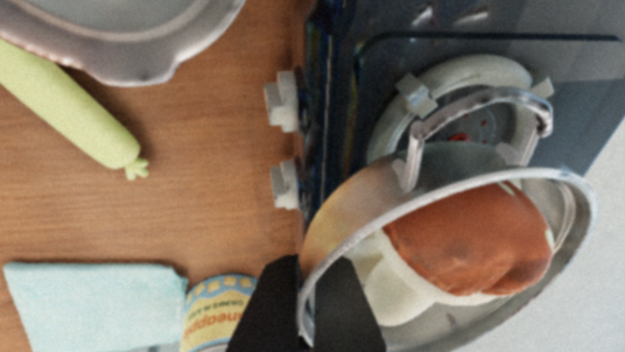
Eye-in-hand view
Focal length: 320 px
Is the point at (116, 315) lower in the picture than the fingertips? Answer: Yes
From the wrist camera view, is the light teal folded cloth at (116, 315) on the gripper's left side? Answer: Yes
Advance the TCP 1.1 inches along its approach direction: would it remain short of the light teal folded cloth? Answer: Yes
